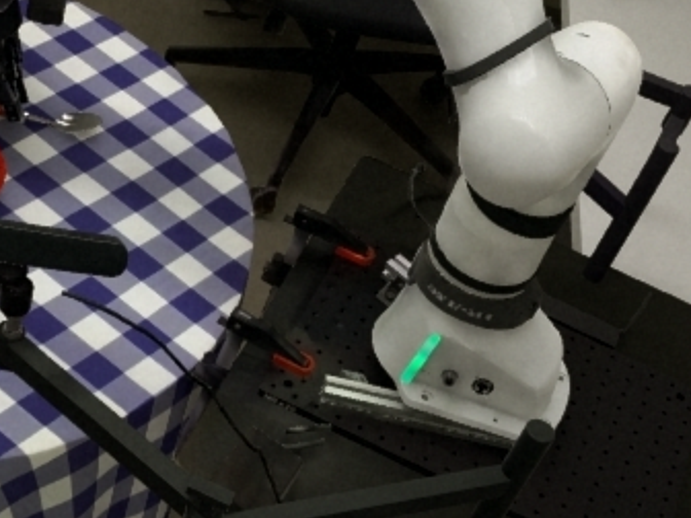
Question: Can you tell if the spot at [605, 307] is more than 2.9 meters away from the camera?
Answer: No.

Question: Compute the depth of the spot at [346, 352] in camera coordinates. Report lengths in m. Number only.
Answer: 1.57

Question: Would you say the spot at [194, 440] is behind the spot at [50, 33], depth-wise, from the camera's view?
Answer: No.

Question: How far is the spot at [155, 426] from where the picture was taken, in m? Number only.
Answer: 1.59

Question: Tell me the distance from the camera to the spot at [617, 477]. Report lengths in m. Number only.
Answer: 1.55

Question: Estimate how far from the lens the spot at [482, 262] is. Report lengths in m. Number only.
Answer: 1.41

